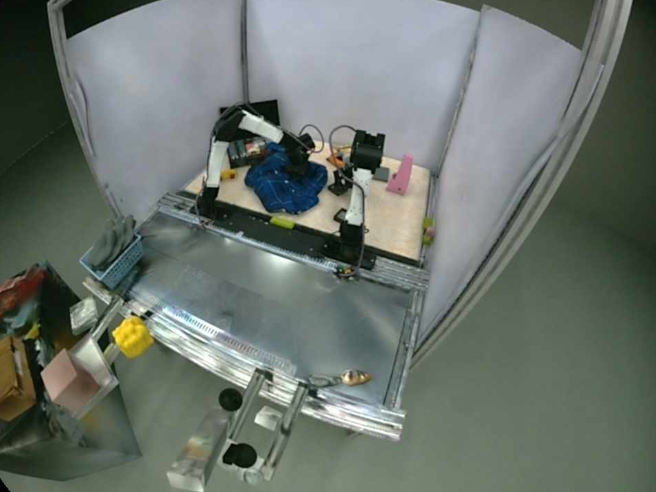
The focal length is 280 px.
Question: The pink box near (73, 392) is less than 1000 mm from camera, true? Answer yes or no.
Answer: Yes.

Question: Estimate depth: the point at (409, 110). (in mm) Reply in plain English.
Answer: About 1309 mm from the camera.

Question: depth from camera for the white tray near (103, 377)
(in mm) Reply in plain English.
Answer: Maybe 567 mm.

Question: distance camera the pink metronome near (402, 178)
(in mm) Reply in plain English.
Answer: It's 1249 mm away.

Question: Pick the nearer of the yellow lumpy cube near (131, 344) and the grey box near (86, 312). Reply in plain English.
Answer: The closer one is the yellow lumpy cube.

